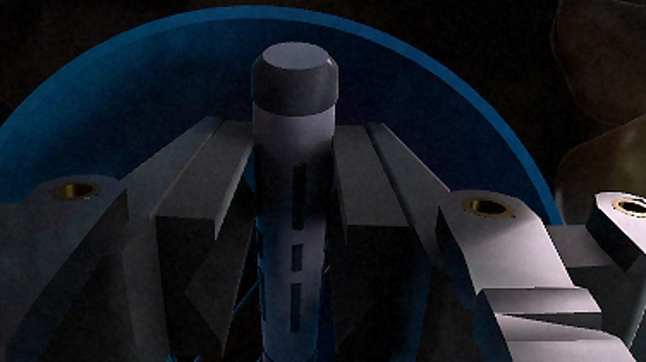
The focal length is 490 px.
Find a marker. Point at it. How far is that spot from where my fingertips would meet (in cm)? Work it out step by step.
Where the fingertips would meet: at (292, 171), depth ≈ 11.1 cm
Marker: at (291, 249), depth ≈ 11.1 cm
Ahead = object depth - fingertip depth = 11.1 - 11.1 = 0.0 cm
Right of the fingertips ≈ 0.0 cm
Down from the fingertips ≈ 1.8 cm
Straight-line distance = √(ahead² + right² + down²) = √(0.0² + 0.0² + 1.8²) = 1.8 cm
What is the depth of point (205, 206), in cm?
6.1
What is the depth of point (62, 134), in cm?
10.4
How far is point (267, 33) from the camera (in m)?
0.105
